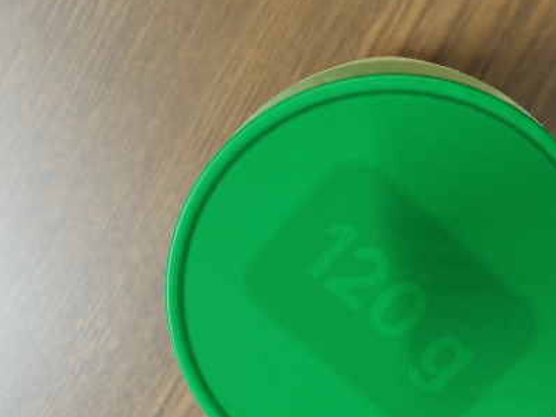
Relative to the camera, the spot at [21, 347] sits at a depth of 21.8 cm.
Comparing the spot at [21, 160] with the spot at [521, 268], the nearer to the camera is the spot at [521, 268].
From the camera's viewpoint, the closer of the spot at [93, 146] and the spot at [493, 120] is the spot at [493, 120].
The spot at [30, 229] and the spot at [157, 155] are 3.8 cm apart.
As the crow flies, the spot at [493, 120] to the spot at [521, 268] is 2.2 cm.
